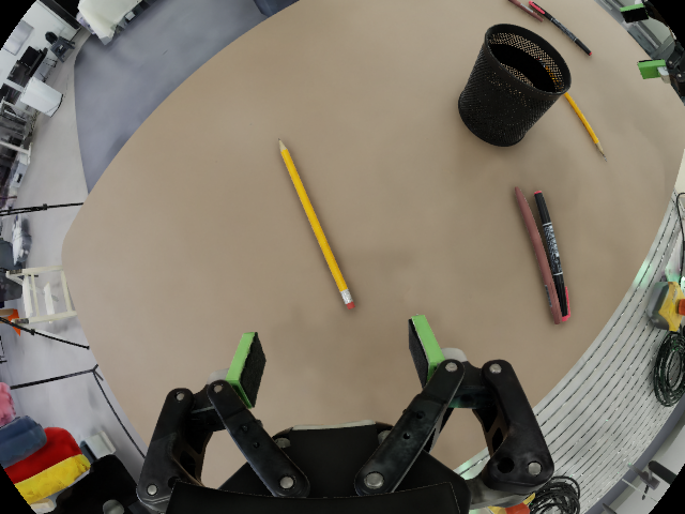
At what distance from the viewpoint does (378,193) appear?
0.815 ft

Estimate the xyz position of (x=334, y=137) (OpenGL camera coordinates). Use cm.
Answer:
(-0.8, 11.9, -25.8)

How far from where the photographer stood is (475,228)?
9.26 inches

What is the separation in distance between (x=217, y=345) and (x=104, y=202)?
0.939ft

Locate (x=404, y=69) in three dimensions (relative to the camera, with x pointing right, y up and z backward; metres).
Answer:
(0.069, 0.212, -0.256)

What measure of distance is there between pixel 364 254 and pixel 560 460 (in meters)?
0.559

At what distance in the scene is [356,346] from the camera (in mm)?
240

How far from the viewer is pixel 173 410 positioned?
88 millimetres

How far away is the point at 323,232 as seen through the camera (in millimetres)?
252

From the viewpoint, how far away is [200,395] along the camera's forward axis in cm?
10.3

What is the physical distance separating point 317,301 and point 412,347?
0.127 m

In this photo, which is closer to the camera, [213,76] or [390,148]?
[390,148]

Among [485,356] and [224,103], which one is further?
[224,103]

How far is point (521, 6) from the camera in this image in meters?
0.237

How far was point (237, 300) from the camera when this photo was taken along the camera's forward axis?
0.845 ft

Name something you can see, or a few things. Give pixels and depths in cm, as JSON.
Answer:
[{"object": "black marker pen", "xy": [548, 226], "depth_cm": 21.6}, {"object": "emergency stop button", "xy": [649, 308], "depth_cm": 29.1}, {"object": "black mesh pen holder", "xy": [503, 107], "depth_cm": 18.1}, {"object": "yellow pencil", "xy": [337, 276], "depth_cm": 24.0}]

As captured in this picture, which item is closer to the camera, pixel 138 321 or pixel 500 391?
pixel 500 391

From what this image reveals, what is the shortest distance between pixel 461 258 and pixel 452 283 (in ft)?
0.079
